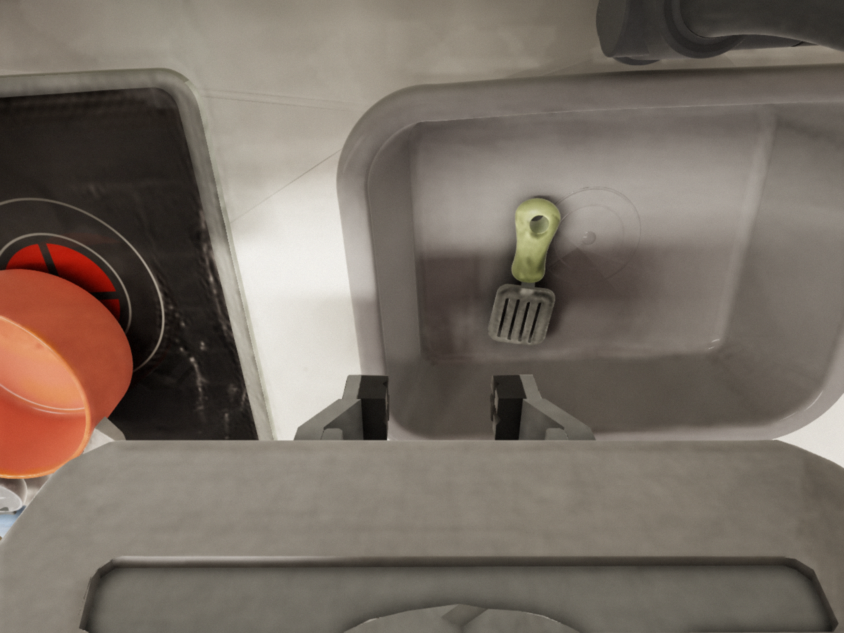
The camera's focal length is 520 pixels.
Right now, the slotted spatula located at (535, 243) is 11.5 cm from the gripper tips.
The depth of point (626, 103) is 19.6 cm.
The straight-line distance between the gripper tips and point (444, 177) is 13.0 cm.
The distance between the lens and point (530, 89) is 19.3 cm.
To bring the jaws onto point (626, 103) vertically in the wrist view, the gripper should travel 9.5 cm up.
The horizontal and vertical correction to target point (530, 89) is 3.4 cm to the right and 10.0 cm up.
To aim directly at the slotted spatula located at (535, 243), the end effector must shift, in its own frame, up.
